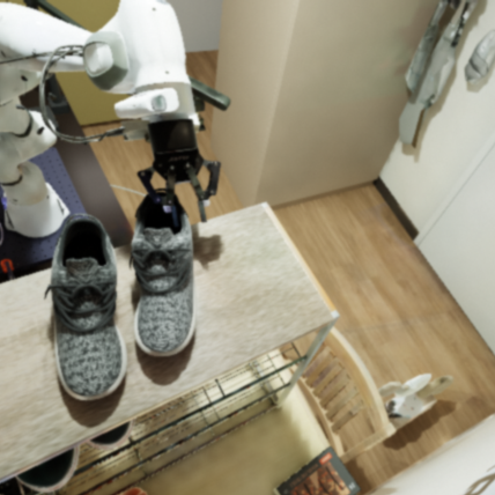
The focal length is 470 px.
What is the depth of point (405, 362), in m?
2.49
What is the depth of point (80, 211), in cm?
159.8
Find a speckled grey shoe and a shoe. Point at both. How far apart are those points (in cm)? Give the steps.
Speckled grey shoe: at (174, 278), depth: about 76.6 cm
Shoe: at (105, 354), depth: about 70.2 cm
Offset across the image: about 14.0 cm
Depth offset = 76.6 - 70.2 = 6.4 cm
Distance = sqrt(offset across the image^2 + depth offset^2) = sqrt(14.0^2 + 6.4^2) = 15.4 cm
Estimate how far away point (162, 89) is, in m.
0.72
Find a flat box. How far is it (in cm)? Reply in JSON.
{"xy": [333, 490], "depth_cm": 129.2}
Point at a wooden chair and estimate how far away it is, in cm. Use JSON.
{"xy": [368, 398], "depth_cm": 142.9}
